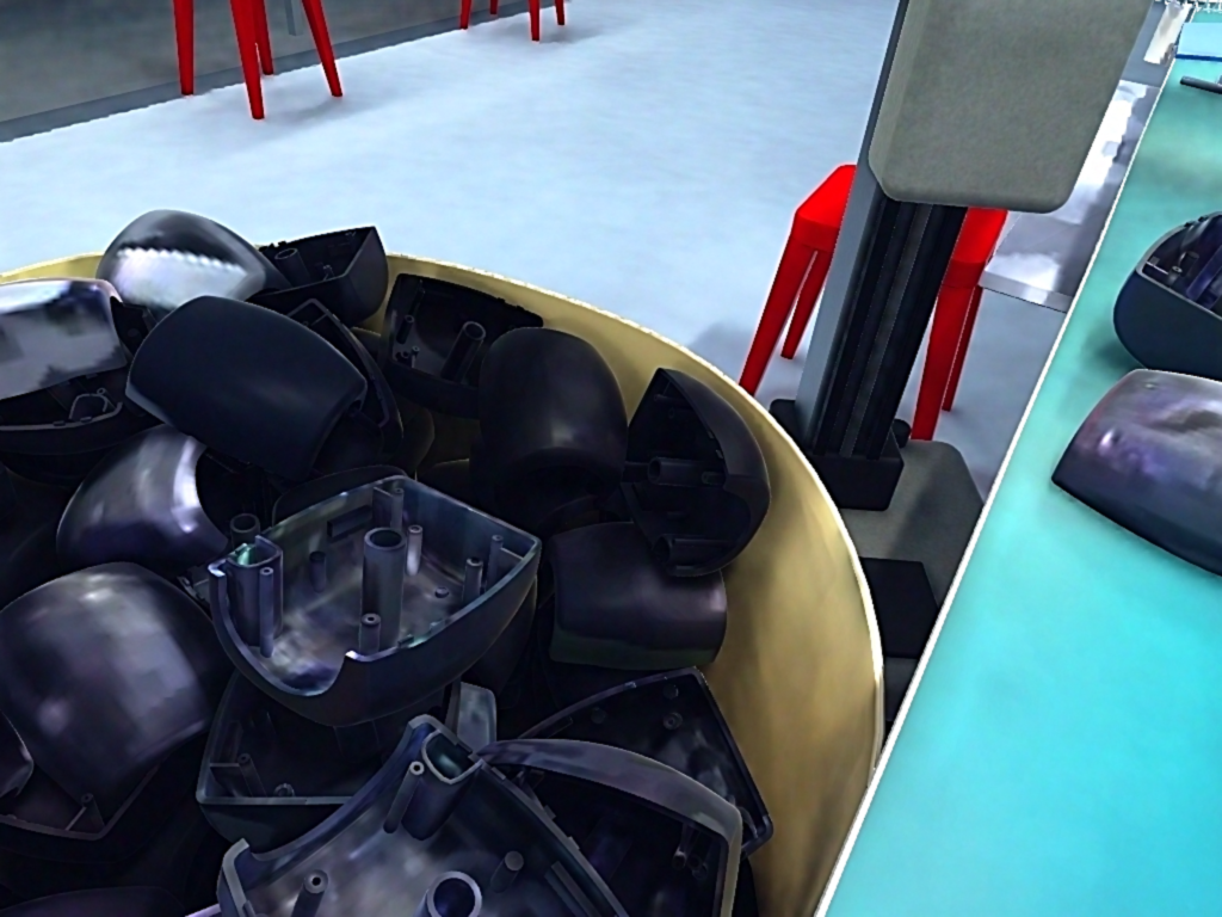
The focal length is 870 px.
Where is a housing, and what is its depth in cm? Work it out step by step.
Location: (201, 381)
Edge pixels: (150, 332), (334, 425)
Span in the image = sqrt((334 - 150)^2 + (425 - 332)^2) = 206 px
Actual span ≈ 12.1 cm
Depth = focal length * actual span / span in the image = 870 * 12.1 / 206 = 51.1 cm
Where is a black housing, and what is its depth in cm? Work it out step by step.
Location: (372, 579)
Edge pixels: (237, 667), (517, 527)
Span in the image = sqrt((517 - 237)^2 + (667 - 527)^2) = 313 px
Actual span ≈ 13.8 cm
Depth = focal length * actual span / span in the image = 870 * 13.8 / 313 = 38.4 cm
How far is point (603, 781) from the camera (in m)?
0.360
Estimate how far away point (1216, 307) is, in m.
0.507
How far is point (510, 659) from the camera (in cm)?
62.5
